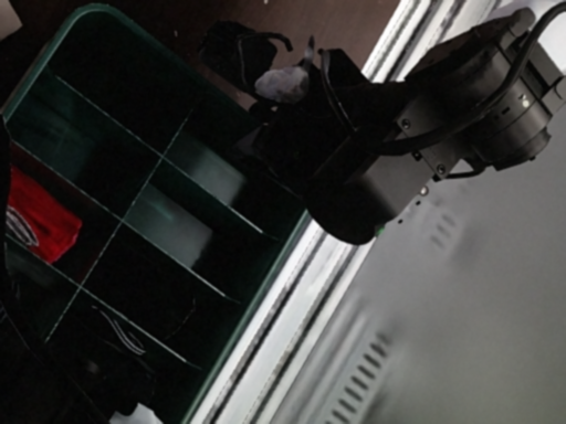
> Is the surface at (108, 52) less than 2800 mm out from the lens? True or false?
true
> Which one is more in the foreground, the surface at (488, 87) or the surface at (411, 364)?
the surface at (488, 87)
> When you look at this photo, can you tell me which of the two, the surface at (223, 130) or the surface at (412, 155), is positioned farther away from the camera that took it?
the surface at (223, 130)
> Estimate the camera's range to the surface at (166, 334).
around 1170 mm
